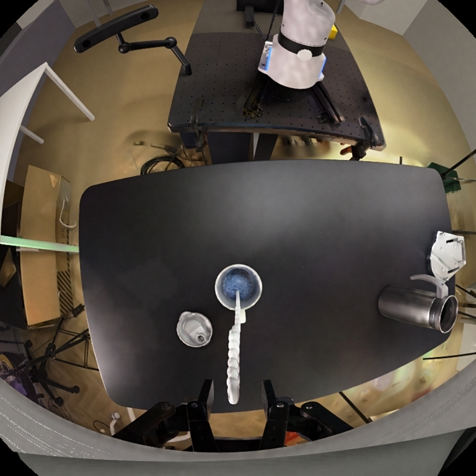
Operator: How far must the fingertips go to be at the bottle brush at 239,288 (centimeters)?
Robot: roughly 25.7 centimeters
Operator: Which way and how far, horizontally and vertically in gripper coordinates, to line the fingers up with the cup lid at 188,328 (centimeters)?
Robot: In the end effector's frame, pointing the fingers straight at the cup lid at 188,328 calls for a shift of 12.1 centimeters to the left and 4.6 centimeters down.
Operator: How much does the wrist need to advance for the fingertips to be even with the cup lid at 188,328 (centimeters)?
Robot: The cup lid at 188,328: 33.3 centimeters.
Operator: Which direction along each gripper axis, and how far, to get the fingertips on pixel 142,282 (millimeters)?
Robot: In gripper coordinates, the offset from the fingertips to pixel 142,282 is 242 millimeters to the left, 62 millimeters up and 337 millimeters forward.
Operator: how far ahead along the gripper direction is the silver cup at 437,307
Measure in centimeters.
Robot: Close to 13.7 centimeters.
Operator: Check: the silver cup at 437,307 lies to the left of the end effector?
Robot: No.
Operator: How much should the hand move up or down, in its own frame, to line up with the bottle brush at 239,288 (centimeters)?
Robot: In the gripper's own frame, the vertical correction needed to align with the bottle brush at 239,288 is 6.4 centimeters up.
